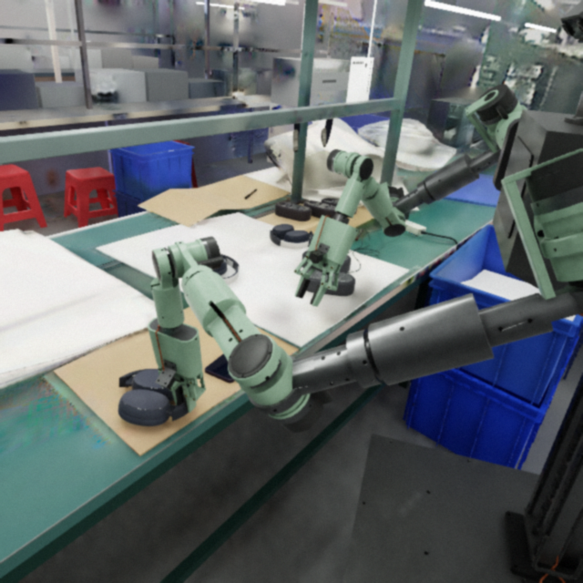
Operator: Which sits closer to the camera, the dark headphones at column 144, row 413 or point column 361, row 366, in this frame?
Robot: point column 361, row 366
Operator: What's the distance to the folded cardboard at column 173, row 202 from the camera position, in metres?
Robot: 2.17 m
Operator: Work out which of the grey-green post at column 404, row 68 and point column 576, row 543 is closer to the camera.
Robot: point column 576, row 543
